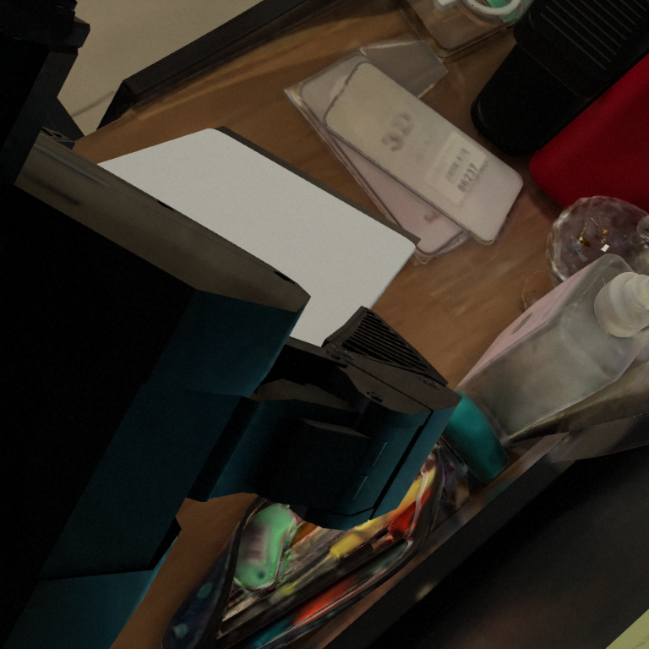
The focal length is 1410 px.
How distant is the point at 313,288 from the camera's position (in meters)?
0.37

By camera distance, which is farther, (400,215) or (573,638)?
(400,215)

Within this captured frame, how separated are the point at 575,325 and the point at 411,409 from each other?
1.698ft

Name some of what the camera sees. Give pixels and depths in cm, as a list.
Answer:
- navy pencil case (211, 593): 74.5 cm
- screen protector packet (398, 117): 93.2 cm
- pump bottle (539, 355): 78.7 cm

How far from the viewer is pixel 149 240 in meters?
0.18

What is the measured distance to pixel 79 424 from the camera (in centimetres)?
16.8

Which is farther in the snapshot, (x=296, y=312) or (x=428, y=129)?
(x=428, y=129)

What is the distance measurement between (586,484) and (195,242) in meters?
0.69

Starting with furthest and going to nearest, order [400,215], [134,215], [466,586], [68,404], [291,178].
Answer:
[400,215] → [466,586] → [291,178] → [134,215] → [68,404]

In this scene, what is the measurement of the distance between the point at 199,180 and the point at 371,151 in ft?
1.69

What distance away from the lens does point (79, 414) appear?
0.17 m

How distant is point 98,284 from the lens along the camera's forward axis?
166 mm

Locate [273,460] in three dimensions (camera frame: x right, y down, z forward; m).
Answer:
(-0.008, 0.022, 0.231)

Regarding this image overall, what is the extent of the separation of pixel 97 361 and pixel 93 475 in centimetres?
1.4

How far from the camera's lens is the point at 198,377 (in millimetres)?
175

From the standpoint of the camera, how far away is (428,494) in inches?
31.77

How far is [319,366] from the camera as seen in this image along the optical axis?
9.87 inches

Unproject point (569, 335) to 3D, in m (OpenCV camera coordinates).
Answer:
(0.132, 0.006, 0.759)
